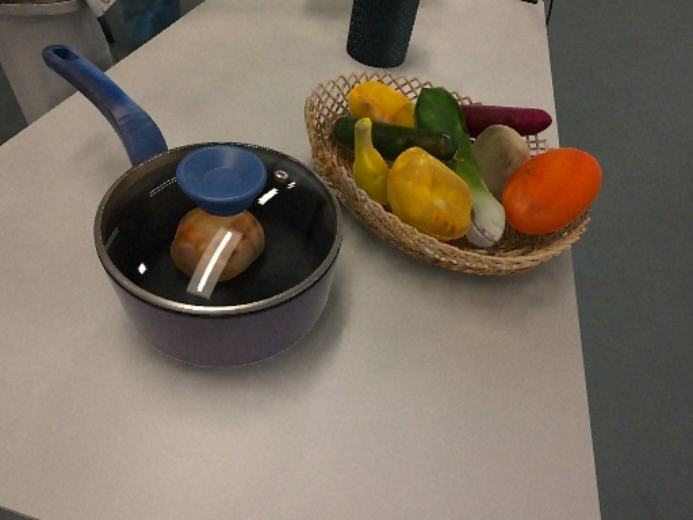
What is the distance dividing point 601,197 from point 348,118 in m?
1.730

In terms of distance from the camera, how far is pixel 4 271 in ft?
1.184

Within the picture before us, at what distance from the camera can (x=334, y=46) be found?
0.707 meters

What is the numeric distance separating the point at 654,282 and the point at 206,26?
64.48 inches

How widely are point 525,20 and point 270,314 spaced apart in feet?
3.026

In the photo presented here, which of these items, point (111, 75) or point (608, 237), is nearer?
point (111, 75)

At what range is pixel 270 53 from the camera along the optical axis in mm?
661

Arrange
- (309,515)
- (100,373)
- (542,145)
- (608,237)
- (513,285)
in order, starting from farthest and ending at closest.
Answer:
(608,237) > (542,145) > (513,285) > (100,373) > (309,515)

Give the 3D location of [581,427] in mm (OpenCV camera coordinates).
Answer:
(186, 133, 350)

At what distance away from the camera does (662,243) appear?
1712mm

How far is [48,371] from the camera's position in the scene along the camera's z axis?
0.315 metres

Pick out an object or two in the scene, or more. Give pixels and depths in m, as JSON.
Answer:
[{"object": "yellow bell pepper", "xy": [422, 203], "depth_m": 0.376}, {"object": "glass pot lid", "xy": [177, 233], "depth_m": 0.285}, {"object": "orange fruit", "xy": [555, 203], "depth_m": 0.400}]

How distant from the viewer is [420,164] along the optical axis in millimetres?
369

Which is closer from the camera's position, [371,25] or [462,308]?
[462,308]

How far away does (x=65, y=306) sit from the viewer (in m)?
0.349

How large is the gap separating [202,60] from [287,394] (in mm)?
503

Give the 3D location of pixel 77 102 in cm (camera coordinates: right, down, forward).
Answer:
(-31.5, -18.5, 51.7)

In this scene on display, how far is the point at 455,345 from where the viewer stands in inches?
14.98
